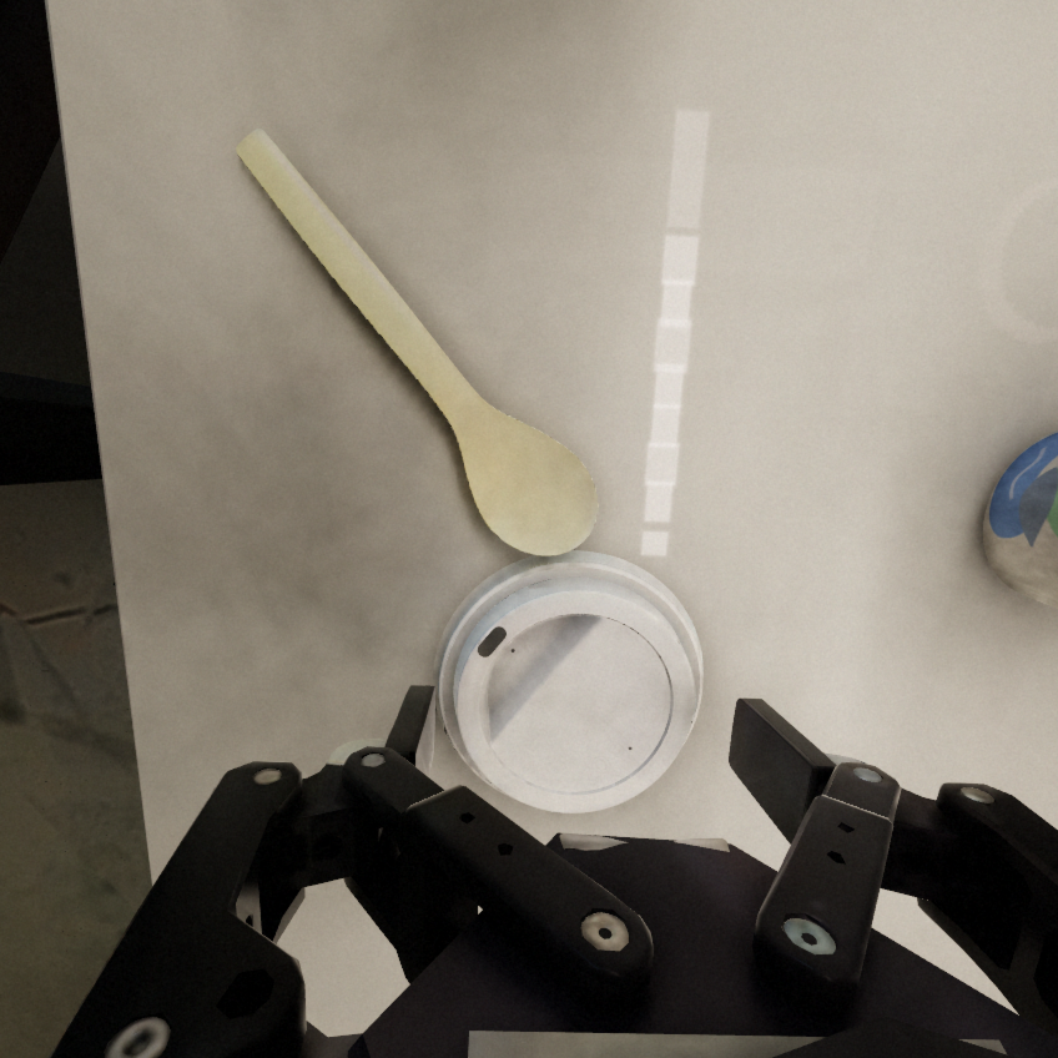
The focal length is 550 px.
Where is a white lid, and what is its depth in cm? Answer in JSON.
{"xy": [606, 623], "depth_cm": 16.8}
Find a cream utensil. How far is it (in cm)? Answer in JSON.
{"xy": [547, 480], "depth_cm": 17.2}
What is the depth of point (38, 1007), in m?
1.261
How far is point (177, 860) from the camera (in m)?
0.080
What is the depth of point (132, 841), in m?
1.181
